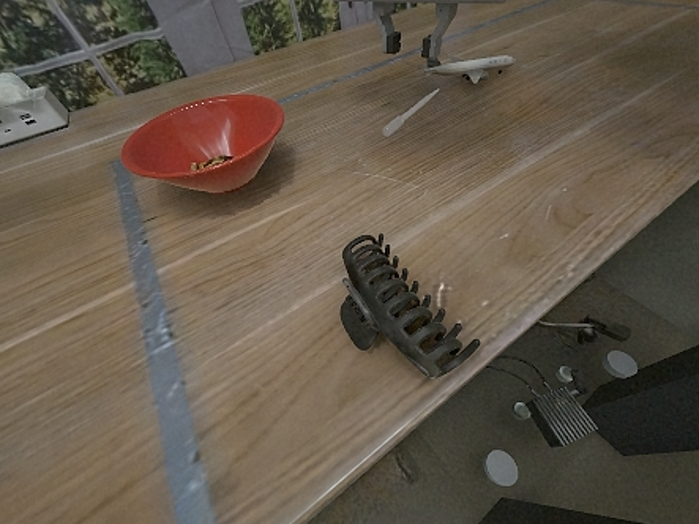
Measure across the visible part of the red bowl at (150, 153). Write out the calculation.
Real size ≈ 15.5 cm
Opposite edges: (123, 144), (272, 144)
Size in the image = 272 - 123 = 149 px
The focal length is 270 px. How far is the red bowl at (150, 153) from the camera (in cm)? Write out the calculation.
Distance from the camera = focal length × real size / size in the image = 270 × 15.5 / 149 = 28.1 cm
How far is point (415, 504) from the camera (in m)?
0.79
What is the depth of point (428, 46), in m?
0.29
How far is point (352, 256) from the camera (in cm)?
19.8
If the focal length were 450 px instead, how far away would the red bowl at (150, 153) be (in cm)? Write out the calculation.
Distance from the camera = focal length × real size / size in the image = 450 × 15.5 / 149 = 46.8 cm
